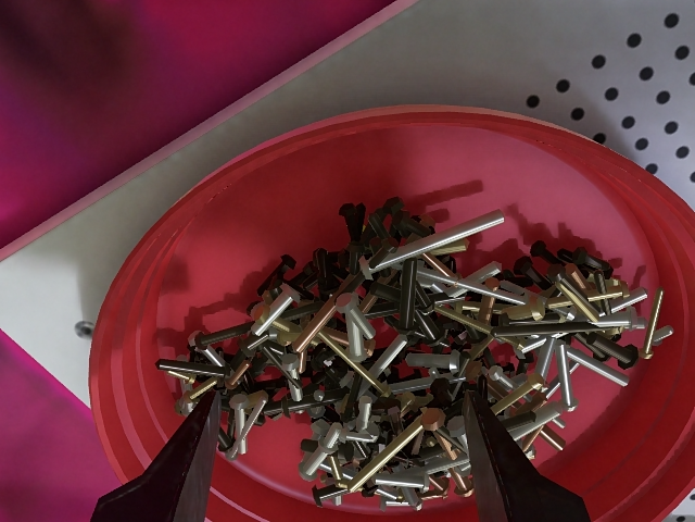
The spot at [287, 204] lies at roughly six inches from the camera.
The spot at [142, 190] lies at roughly six inches from the camera.
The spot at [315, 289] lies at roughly seven inches from the camera.
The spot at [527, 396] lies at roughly six inches from the camera.
